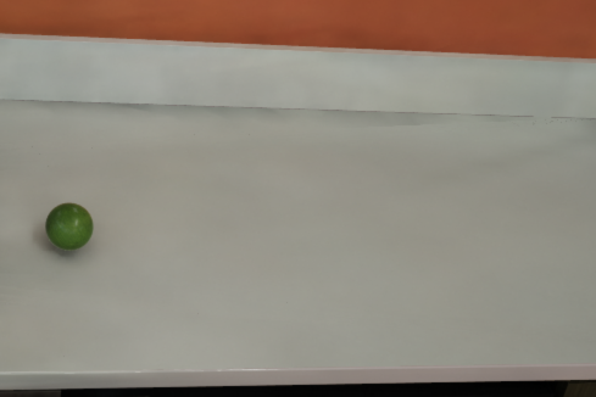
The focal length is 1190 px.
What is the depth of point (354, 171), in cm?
174.2
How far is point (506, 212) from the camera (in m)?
1.70
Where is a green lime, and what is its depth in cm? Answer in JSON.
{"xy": [76, 223], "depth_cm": 144.9}
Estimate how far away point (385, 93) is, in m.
1.90
